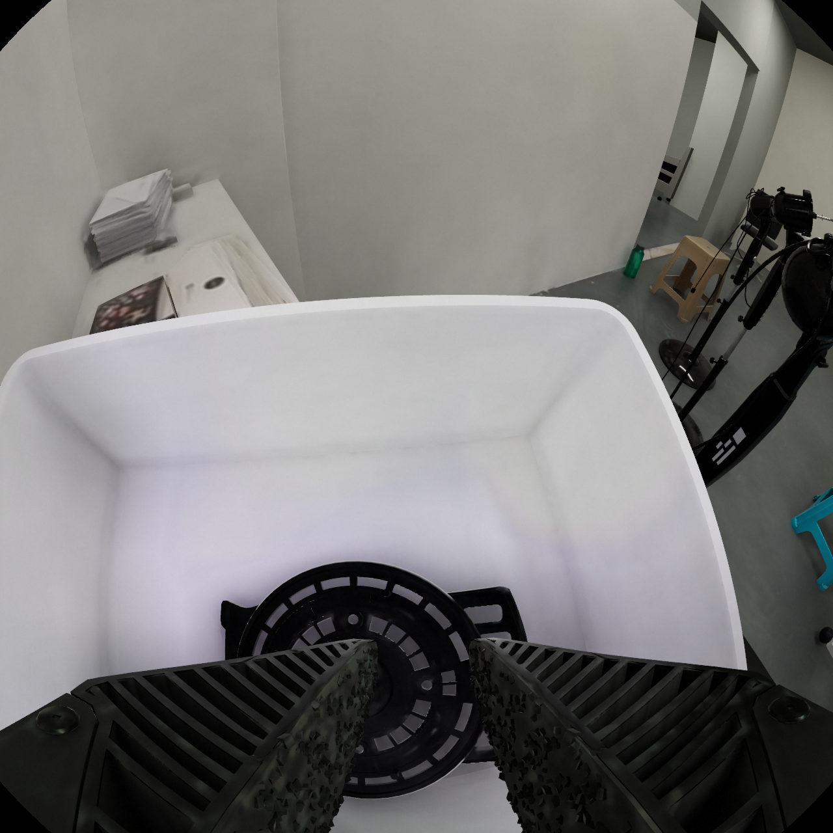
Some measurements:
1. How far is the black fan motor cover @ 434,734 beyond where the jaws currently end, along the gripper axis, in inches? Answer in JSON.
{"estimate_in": 2.6}
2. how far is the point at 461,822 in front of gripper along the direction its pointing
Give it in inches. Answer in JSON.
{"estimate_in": 1.6}
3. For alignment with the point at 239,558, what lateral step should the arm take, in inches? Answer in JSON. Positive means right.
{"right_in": -3.6}
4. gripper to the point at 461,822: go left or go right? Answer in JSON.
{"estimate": "right"}
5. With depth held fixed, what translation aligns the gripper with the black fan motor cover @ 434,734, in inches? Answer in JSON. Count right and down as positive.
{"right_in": 0.2, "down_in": 2.9}
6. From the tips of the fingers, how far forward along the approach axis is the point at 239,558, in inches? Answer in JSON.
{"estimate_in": 4.4}
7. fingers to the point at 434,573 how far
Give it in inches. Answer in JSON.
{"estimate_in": 4.8}
